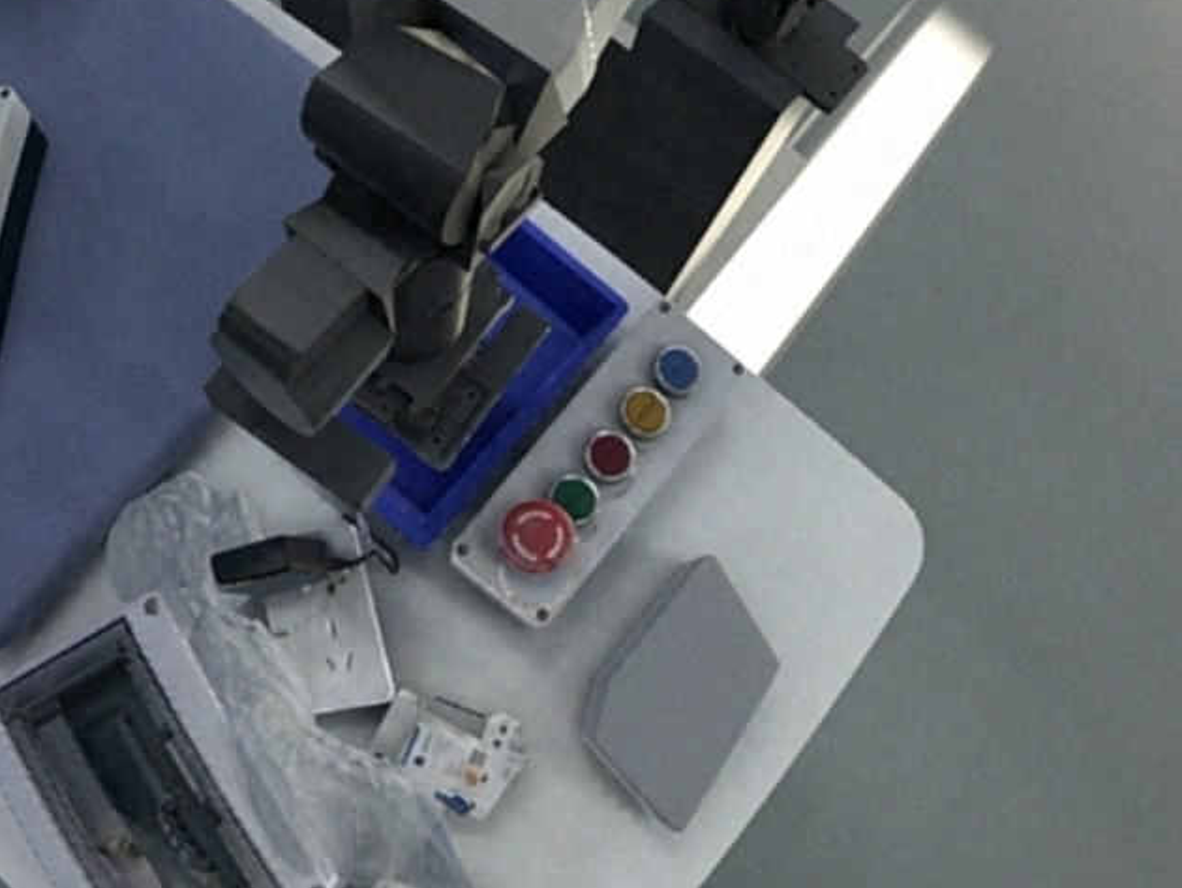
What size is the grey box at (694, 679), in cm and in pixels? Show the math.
True size ≈ 12.5 cm
Opposite edges: (617, 778), (750, 610)
Size in the image = sqrt((750 - 617)^2 + (778 - 610)^2) = 214 px
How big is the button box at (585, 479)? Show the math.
True size ≈ 20.6 cm
Opposite edges: (489, 596), (709, 332)
Size in the image = sqrt((709 - 489)^2 + (596 - 332)^2) = 344 px
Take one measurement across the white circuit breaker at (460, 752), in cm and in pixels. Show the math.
True size ≈ 8.2 cm
Opposite edges: (394, 702), (506, 787)
Size in the image = sqrt((506 - 394)^2 + (787 - 702)^2) = 141 px
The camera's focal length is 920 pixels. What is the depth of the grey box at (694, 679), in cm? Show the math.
Distance from the camera = focal length * true size / size in the image = 920 * 12.5 / 214 = 53.7 cm
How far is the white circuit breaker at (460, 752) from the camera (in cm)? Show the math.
Distance from the camera = focal length * true size / size in the image = 920 * 8.2 / 141 = 53.5 cm
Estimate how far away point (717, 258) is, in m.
1.427
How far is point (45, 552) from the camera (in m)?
0.500
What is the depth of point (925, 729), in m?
1.323
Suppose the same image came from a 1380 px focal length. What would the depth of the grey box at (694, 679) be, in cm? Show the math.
Distance from the camera = focal length * true size / size in the image = 1380 * 12.5 / 214 = 80.6 cm
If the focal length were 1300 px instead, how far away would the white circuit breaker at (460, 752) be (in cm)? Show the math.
Distance from the camera = focal length * true size / size in the image = 1300 * 8.2 / 141 = 75.6 cm
